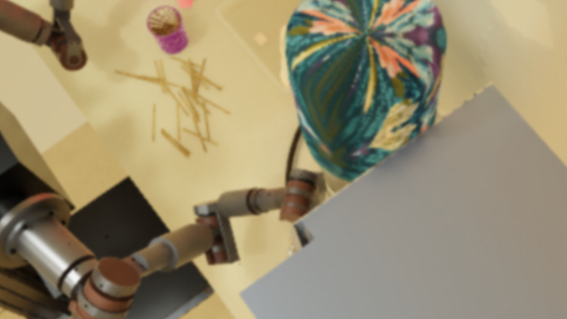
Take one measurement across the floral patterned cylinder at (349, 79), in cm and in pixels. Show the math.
Real size ~ 28.0 cm
Edges: (291, 95), (445, 54)
Apparent size = sqrt((445 - 291)**2 + (95 - 54)**2) = 159 px
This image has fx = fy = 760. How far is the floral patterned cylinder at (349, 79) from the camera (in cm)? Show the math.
Distance = focal length * real size / apparent size = 760 * 28.0 / 159 = 133.8 cm
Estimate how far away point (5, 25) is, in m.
1.75
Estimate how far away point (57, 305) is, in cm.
221.0
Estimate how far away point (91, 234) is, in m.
2.45
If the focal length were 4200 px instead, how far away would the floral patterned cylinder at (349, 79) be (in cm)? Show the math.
Distance = focal length * real size / apparent size = 4200 * 28.0 / 159 = 739.6 cm
